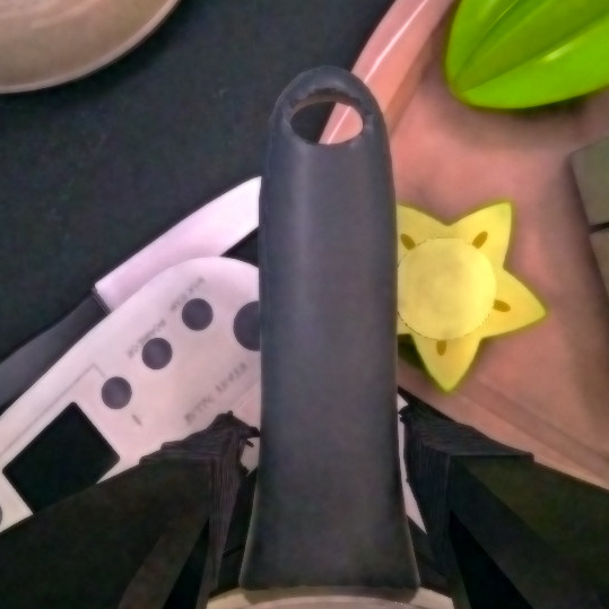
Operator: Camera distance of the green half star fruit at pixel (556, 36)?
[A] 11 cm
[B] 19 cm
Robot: B
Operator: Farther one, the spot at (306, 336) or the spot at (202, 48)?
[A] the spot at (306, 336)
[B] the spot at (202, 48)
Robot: B
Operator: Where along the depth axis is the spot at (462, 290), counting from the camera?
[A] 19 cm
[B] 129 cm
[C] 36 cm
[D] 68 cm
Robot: A
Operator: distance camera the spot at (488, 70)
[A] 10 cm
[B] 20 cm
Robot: B
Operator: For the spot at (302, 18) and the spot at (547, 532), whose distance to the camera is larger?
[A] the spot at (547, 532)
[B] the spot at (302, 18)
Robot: B
